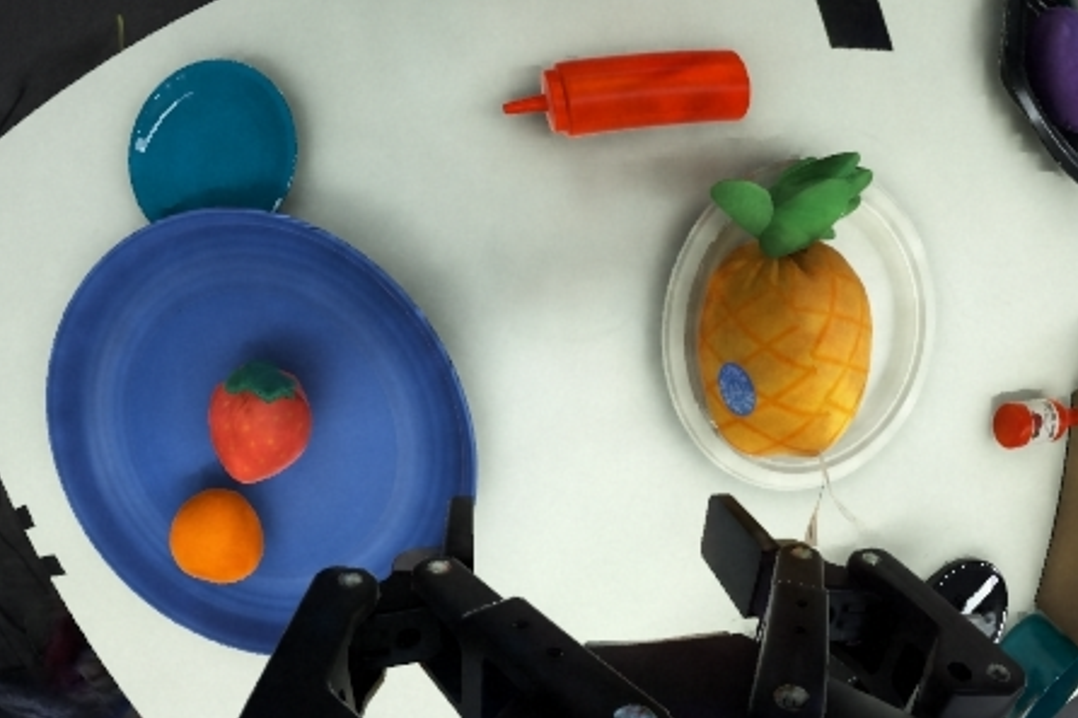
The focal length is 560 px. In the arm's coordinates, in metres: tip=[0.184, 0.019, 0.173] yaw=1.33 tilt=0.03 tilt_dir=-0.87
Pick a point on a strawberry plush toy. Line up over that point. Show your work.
Strawberry plush toy: at (247, 424)
Where the gripper would land: (550, 400)
Offset right in the image ~ -0.136 m
Offset up in the image ~ 0.005 m, ignoring height (the point only appears below the landing spot because of the viewpoint)
Image right, in the arm's axes = (cos(yaw), sin(yaw)) = (cos(1.33), sin(1.33)) = (0.238, 0.971)
Image up, in the arm's axes = (-sin(yaw), cos(yaw)) = (-0.971, 0.238)
Move = offset right * image right + offset up * image up = -0.136 * (0.238, 0.971) + 0.005 * (-0.971, 0.238) = (-0.037, -0.131) m
Target = tip + move = (0.184, 0.019) + (-0.037, -0.131) = (0.147, -0.112) m
Length of the move = sqrt((-0.037)**2 + (-0.131)**2) = 0.136 m
Lined up before moving (within 0.02 m)? 0.136 >= 0.02, so no
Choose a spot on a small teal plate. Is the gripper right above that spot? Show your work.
Small teal plate: at (213, 139)
Where the gripper would land: (550, 400)
Offset right in the image ~ -0.171 m
Offset up in the image ~ 0.138 m
Image right, in the arm's axes = (cos(yaw), sin(yaw)) = (cos(1.33), sin(1.33)) = (0.238, 0.971)
Image up, in the arm's axes = (-sin(yaw), cos(yaw)) = (-0.971, 0.238)
Move = offset right * image right + offset up * image up = -0.171 * (0.238, 0.971) + 0.138 * (-0.971, 0.238) = (-0.175, -0.133) m
Target = tip + move = (0.184, 0.019) + (-0.175, -0.133) = (0.009, -0.114) m
Length of the move = sqrt((-0.175)**2 + (-0.133)**2) = 0.220 m
Lined up (within 0.02 m)? 0.220 >= 0.02, so no
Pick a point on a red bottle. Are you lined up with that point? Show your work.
Red bottle: at (569, 107)
Where the gripper would land: (550, 400)
Offset right in the image ~ 0.001 m
Offset up in the image ~ 0.139 m
Image right, in the arm's axes = (cos(yaw), sin(yaw)) = (cos(1.33), sin(1.33)) = (0.238, 0.971)
Image up, in the arm's axes = (-sin(yaw), cos(yaw)) = (-0.971, 0.238)
Move = offset right * image right + offset up * image up = 0.001 * (0.238, 0.971) + 0.139 * (-0.971, 0.238) = (-0.135, 0.034) m
Target = tip + move = (0.184, 0.019) + (-0.135, 0.034) = (0.049, 0.053) m
Length of the move = sqrt((-0.135)**2 + 0.034**2) = 0.139 m
Lined up (within 0.02 m)? 0.139 >= 0.02, so no
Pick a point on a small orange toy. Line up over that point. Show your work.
Small orange toy: at (216, 533)
Where the gripper would land: (550, 400)
Offset right in the image ~ -0.169 m
Offset up in the image ~ -0.058 m
Image right, in the arm's axes = (cos(yaw), sin(yaw)) = (cos(1.33), sin(1.33)) = (0.238, 0.971)
Image up, in the arm's axes = (-sin(yaw), cos(yaw)) = (-0.971, 0.238)
Move = offset right * image right + offset up * image up = -0.169 * (0.238, 0.971) + (-0.058) * (-0.971, 0.238) = (0.016, -0.178) m
Target = tip + move = (0.184, 0.019) + (0.016, -0.178) = (0.200, -0.159) m
Length of the move = sqrt(0.016**2 + (-0.178)**2) = 0.179 m
Lined up before moving (within 0.02 m)? 0.179 >= 0.02, so no
